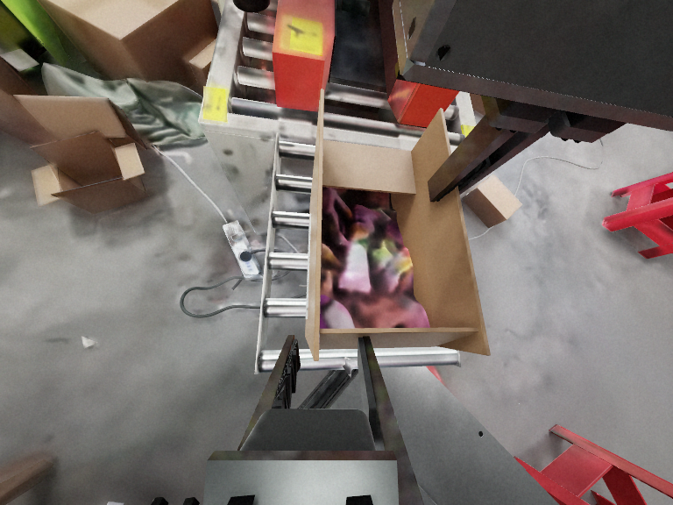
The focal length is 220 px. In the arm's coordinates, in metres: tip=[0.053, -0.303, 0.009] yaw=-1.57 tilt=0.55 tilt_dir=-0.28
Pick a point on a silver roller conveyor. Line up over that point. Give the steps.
Silver roller conveyor: pixel (306, 151)
Spot straight below the gripper: (325, 345)
Offset right in the image ≈ -0.018 m
Offset up in the image ≈ 0.290 m
Image right, in the arm's axes = (cos(yaw), sin(yaw)) = (cos(-1.57), sin(-1.57)) = (0.001, -1.000)
Image up, in the arm's axes = (-sin(yaw), cos(yaw)) = (1.000, 0.001)
Move = offset right × image right + offset up × image up = -0.018 × (0.001, -1.000) + 0.290 × (1.000, 0.001) = (0.290, 0.018) m
Target = tip + move = (0.053, -0.303) + (0.290, 0.018) = (0.343, -0.285) m
Length of the move = √(0.290² + 0.018²) = 0.291 m
Lined up before the move (within 0.02 m)? 0.291 ≥ 0.02, so no
